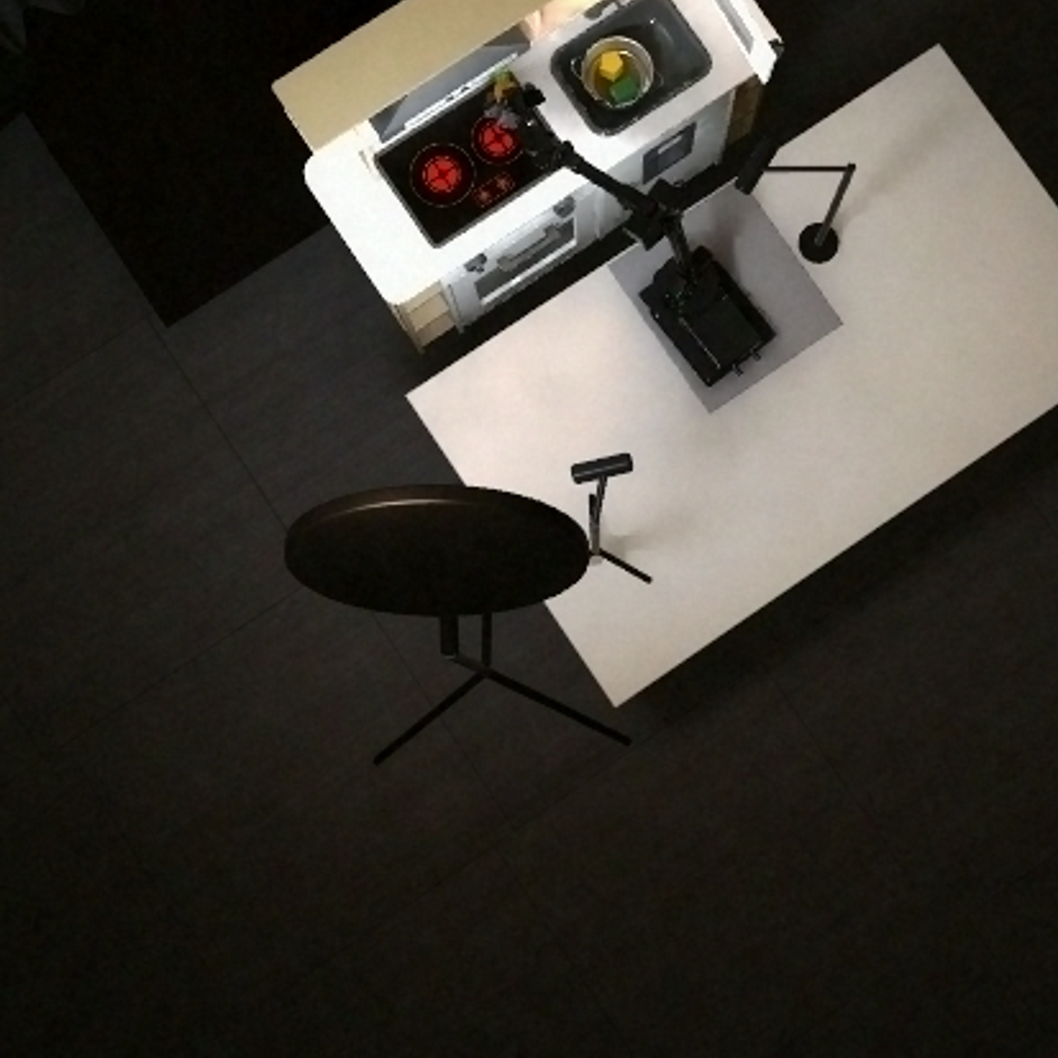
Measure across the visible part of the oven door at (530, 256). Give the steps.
Actual span ≈ 30.0 cm
Edge pixels: (456, 305), (594, 215)
Span in pixels = √((594 − 456)² + (305 − 215)²) = 165 px
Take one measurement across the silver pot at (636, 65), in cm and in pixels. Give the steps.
Actual span ≈ 12.3 cm
Edge pixels: (589, 92), (647, 51)
Span in pixels = √((647 − 589)² + (92 − 51)²) = 71 px
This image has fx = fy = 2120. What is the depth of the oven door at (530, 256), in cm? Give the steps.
Depth = focal length × actual span / span in pixels = 2120 × 30.0 / 165 = 385.5 cm
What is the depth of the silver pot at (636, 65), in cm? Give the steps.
Depth = focal length × actual span / span in pixels = 2120 × 12.3 / 71 = 367.3 cm
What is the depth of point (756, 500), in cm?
358.6
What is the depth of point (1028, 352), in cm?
363.8
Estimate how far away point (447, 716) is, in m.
3.94
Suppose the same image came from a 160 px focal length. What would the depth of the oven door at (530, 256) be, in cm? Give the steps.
Depth = focal length × actual span / span in pixels = 160 × 30.0 / 165 = 29.1 cm
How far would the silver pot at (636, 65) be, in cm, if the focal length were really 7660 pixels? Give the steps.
Depth = focal length × actual span / span in pixels = 7660 × 12.3 / 71 = 1327.0 cm
